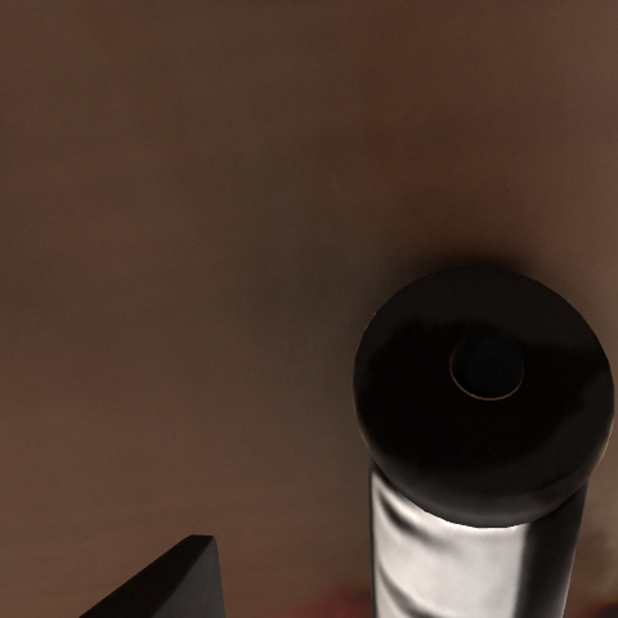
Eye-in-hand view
Query: How should the TCP move vertically in its camera image, up or down, to point straight at the surface at <493, 271>?
a. down b. up
Result: b
Query: How much farther forward along the tool axis is the surface at <483, 392> than the fingertips?
Result: 0.7 cm
Query: The surface at <493, 271>: how far in front of the fingers, along the direction the hand points?
Result: 1.2 cm
Query: Teleop question: on the wrist feed, do I drive up or down to aim at the surface at <483, 392>?
a. down b. up
Result: b
Query: Sideways move to line up with the surface at <483, 392>, please.
Result: right: 0.5 cm
